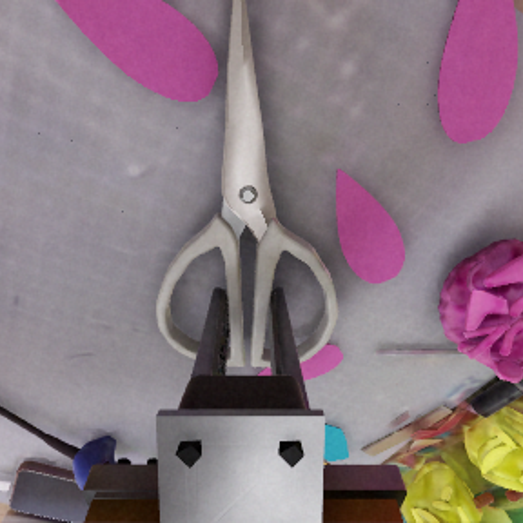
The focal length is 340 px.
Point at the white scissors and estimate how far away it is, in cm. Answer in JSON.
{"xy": [253, 186], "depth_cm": 13.4}
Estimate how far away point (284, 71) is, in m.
0.12
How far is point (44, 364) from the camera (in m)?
0.21
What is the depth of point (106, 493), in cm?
8.3
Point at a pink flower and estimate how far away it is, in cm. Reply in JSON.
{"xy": [485, 300], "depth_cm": 14.5}
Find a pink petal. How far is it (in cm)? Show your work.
Position in the image: (148, 60)
Edge pixels: (116, 67), (168, 4)
Size in the image = sqrt((168 - 116)^2 + (67 - 4)^2) = 82 px
True size ≈ 2.7 cm
Depth = focal length * true size / size in the image = 340 * 2.7 / 82 = 11.2 cm
